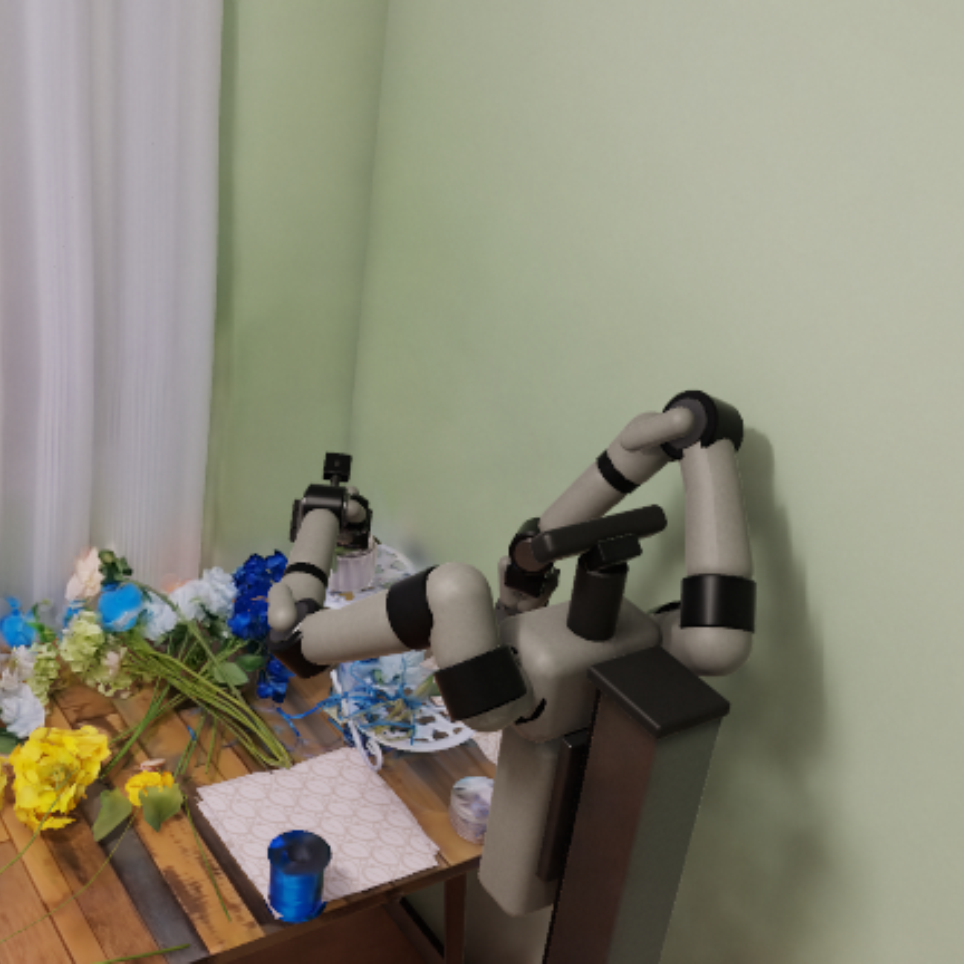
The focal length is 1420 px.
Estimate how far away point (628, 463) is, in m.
1.78
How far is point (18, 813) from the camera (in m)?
2.05
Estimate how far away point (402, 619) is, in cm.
164.3
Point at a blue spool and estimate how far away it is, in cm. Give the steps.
Position in the image: (288, 887)
Edge pixels: (294, 923), (301, 830)
Size in pixels = √((301 - 294)² + (923 - 830)²) = 93 px
Actual size ≈ 12.5 cm
Distance from the camera = focal length · actual size / size in pixels = 1420 · 12.5 / 93 = 190.9 cm
